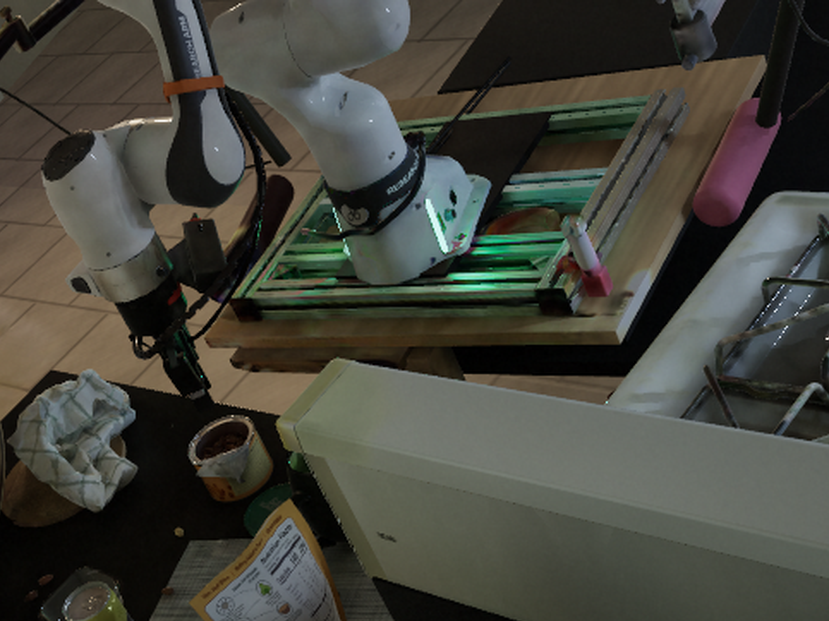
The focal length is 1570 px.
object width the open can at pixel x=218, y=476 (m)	0.09
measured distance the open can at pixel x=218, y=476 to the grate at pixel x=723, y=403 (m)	0.66
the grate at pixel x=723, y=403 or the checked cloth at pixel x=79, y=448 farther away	checked cloth
